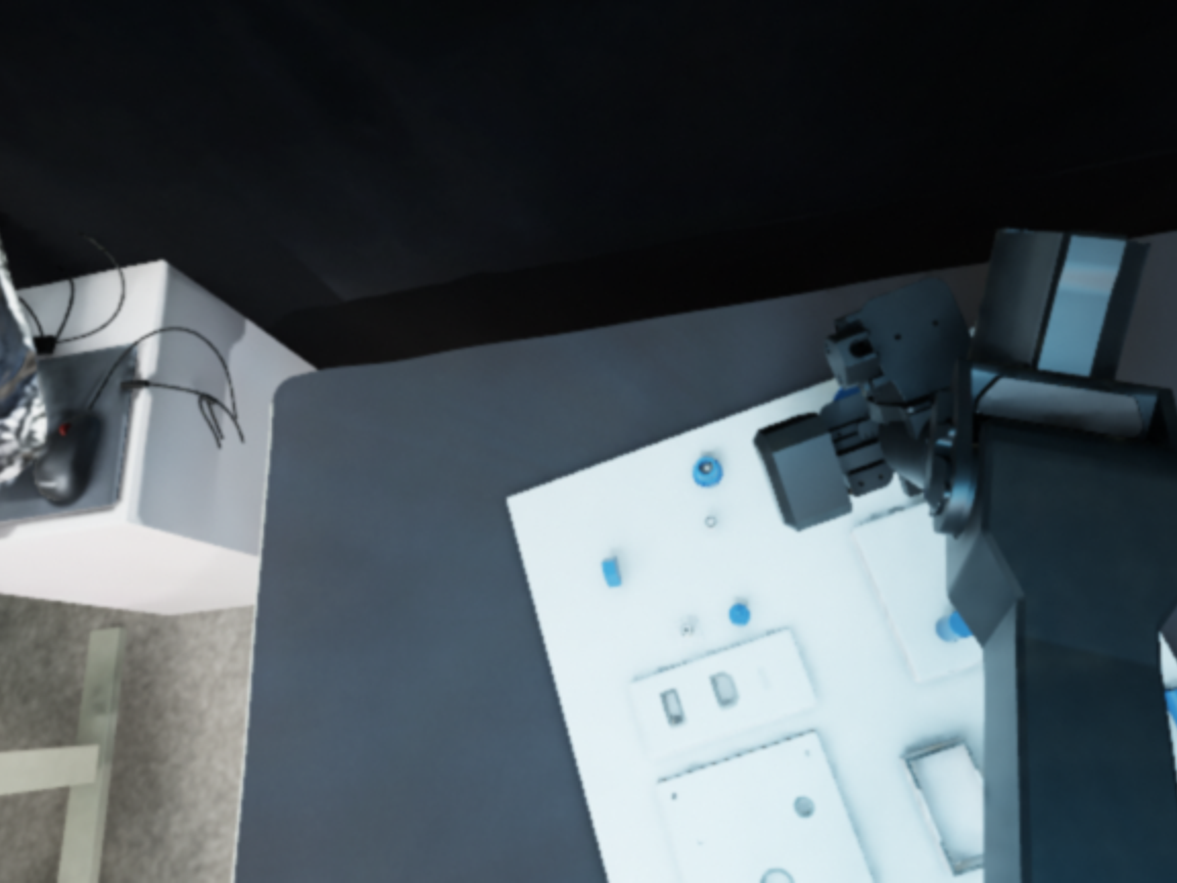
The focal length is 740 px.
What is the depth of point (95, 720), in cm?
151.3
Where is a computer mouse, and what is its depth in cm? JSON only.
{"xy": [60, 452], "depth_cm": 91.7}
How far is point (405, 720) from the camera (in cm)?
54.5
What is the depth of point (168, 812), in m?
1.451
